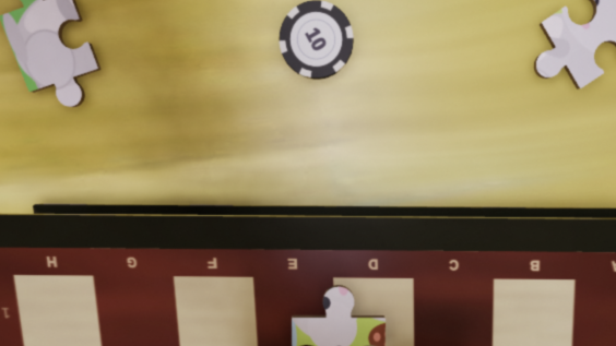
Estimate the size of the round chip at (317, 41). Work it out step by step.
True size ≈ 4.1 cm
Edge pixels: (298, 4), (334, 75)
Apparent size = √((334 − 298)² + (75 − 4)²) = 80 px
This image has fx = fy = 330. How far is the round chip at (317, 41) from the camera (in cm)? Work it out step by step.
Distance = focal length × true size / apparent size = 330 × 4.1 / 80 = 16.9 cm
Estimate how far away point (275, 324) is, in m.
0.15
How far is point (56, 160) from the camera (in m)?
0.19
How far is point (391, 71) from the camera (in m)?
0.18
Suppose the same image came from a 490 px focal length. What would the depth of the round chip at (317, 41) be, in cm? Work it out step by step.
Distance = focal length × true size / apparent size = 490 × 4.1 / 80 = 25.1 cm
